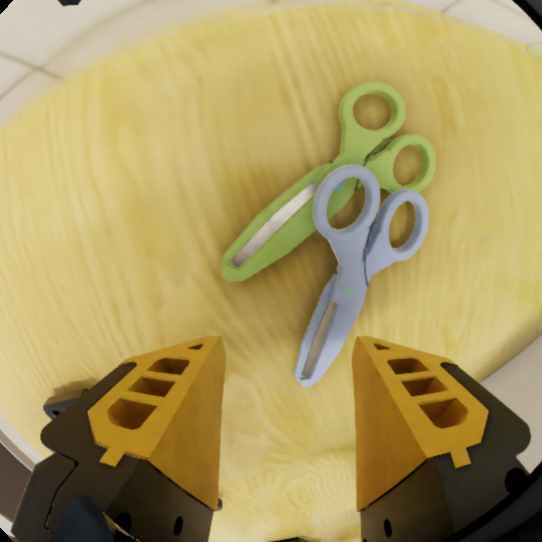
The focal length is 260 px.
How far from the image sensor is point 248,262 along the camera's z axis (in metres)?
0.12

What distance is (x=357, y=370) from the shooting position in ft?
0.28

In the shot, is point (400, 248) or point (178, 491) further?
point (400, 248)

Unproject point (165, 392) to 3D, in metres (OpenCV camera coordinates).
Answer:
(-0.029, 0.034, 0.063)

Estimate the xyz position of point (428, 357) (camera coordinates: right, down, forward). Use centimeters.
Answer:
(4.7, 2.6, 6.7)

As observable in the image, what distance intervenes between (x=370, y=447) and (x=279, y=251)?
0.09m

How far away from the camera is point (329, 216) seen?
0.12 metres

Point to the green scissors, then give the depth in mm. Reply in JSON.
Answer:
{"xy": [283, 227], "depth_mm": 119}

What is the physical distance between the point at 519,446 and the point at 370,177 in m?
0.11

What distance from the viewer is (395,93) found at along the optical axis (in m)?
0.10

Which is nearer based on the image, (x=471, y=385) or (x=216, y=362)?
(x=471, y=385)

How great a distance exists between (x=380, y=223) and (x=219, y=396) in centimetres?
10.3

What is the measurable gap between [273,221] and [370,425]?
0.09m

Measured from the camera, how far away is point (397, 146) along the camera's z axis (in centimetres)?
10.9

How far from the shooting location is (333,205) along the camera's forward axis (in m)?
0.12

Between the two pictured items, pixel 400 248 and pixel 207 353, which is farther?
pixel 400 248

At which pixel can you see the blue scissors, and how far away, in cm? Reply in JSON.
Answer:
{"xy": [314, 350], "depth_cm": 14.4}

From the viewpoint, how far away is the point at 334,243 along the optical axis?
4.59 inches

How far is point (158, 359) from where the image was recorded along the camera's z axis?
7.1 centimetres
